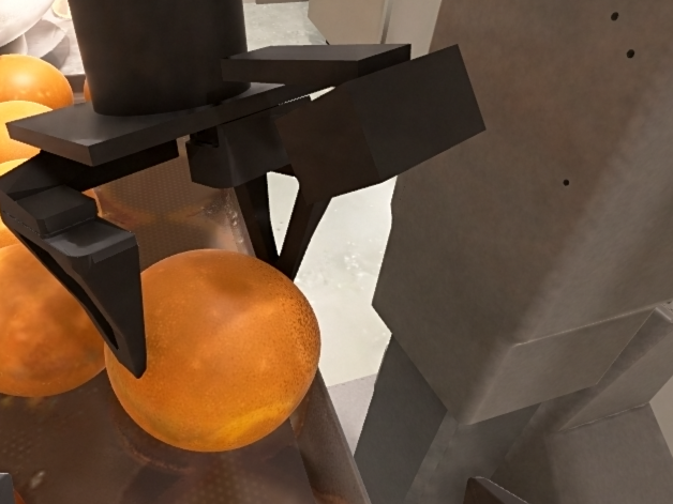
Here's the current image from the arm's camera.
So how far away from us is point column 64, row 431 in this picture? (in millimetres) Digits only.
263
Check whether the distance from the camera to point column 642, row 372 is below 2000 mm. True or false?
true
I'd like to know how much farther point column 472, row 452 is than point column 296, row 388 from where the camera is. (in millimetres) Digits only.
407
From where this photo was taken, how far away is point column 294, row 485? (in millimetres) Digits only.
267
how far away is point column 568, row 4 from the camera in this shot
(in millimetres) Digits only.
342
